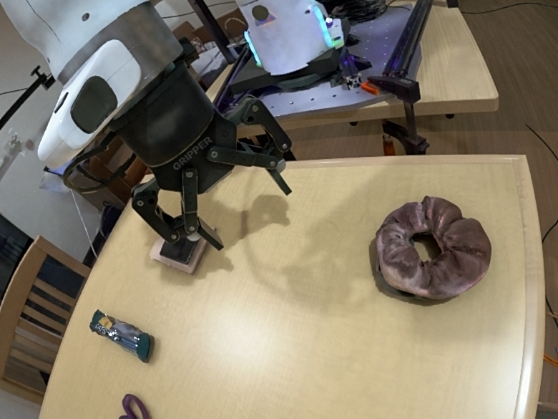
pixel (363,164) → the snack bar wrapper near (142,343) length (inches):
15.2
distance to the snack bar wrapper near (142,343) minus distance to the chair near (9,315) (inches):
-7.5
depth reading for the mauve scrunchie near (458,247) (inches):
8.5
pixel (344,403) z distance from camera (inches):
8.4
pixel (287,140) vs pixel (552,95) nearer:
pixel (287,140)
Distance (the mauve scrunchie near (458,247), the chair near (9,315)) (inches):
39.4
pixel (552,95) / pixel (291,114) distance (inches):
66.7
